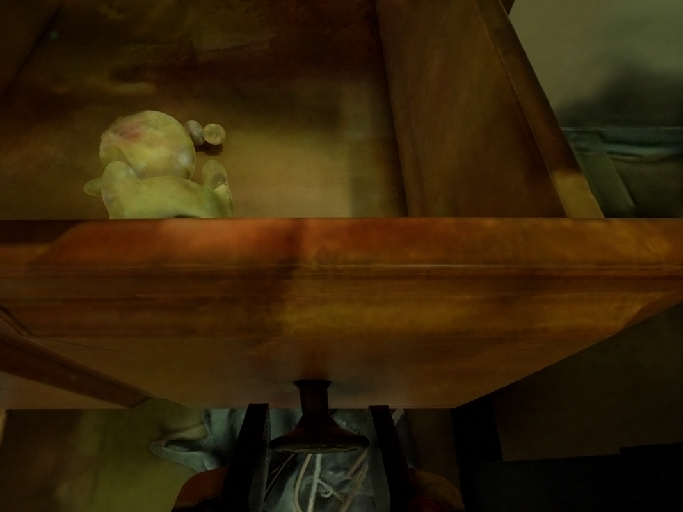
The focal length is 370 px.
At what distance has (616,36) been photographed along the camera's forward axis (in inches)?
32.09

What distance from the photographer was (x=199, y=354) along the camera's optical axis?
9.3cm

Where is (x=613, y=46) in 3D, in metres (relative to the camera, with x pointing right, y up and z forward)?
(0.588, 0.456, 0.835)

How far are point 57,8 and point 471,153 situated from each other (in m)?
0.425

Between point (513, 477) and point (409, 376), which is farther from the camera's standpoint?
point (513, 477)

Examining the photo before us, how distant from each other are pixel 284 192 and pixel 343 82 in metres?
0.120

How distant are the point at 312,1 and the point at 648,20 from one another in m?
0.820

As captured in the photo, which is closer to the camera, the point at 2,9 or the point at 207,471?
the point at 207,471

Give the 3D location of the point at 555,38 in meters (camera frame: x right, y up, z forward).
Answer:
(0.453, 0.464, 0.810)

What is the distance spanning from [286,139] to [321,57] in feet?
0.331

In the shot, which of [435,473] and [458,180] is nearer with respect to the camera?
[458,180]

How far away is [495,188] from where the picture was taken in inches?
4.74

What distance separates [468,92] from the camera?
0.140m

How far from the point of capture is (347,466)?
0.670 metres

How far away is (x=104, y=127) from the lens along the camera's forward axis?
262mm

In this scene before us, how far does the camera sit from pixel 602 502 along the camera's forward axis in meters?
0.309

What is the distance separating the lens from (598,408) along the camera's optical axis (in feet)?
2.498
